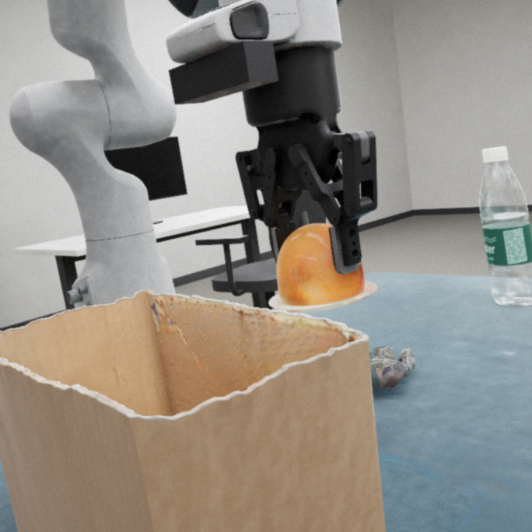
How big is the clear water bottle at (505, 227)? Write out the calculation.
Real size: about 20.1 cm
Edge pixels: (494, 161), (518, 306)
Apparent size = sqrt((518 - 494)^2 + (306 - 161)^2) = 147 px
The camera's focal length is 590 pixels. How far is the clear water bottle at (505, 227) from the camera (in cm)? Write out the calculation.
Depth = focal length * real size / apparent size = 590 * 20.1 / 147 = 80.7 cm
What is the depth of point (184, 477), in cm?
23.1
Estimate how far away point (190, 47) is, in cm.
39.9
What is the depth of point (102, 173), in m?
0.905
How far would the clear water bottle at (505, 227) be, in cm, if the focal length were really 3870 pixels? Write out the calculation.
Depth = focal length * real size / apparent size = 3870 * 20.1 / 147 = 529.2 cm
